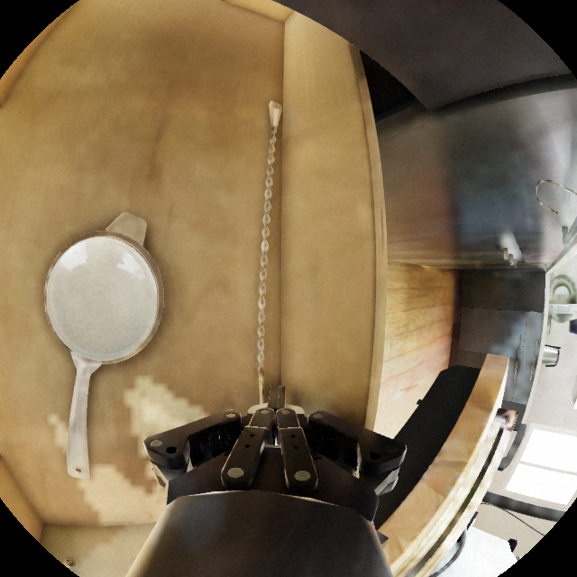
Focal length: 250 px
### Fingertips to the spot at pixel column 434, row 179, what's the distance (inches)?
9.5

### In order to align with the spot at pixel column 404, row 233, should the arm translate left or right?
right

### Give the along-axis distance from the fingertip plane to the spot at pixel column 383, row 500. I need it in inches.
0.6

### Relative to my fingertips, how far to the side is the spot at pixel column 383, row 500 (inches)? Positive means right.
4.6

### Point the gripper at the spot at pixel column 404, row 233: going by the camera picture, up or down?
up

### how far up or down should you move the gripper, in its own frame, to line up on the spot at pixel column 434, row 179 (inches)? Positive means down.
-7.4

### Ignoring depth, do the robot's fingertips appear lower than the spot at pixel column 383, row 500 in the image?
no

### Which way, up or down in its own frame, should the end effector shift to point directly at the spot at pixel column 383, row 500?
down

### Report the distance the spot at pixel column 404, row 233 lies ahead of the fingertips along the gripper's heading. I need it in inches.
11.4

